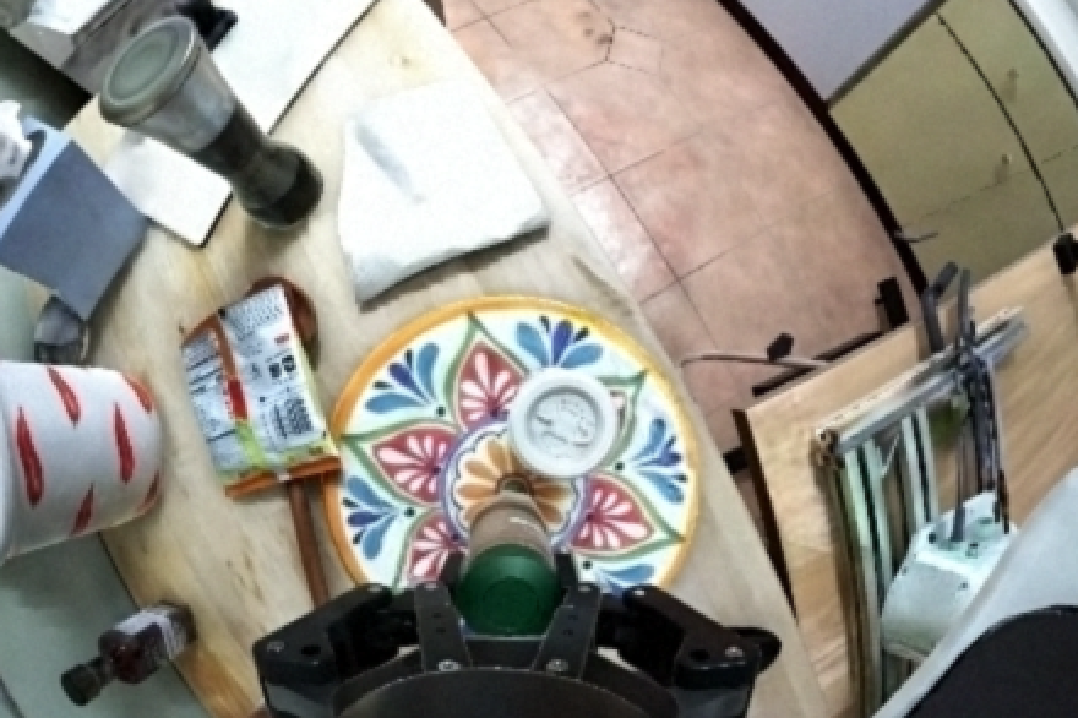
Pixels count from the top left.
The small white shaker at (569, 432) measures 50 millimetres across.
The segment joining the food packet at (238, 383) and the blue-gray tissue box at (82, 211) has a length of 205 millimetres.
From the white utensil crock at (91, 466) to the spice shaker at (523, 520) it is 298 millimetres.
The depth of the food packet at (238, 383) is 296 millimetres.
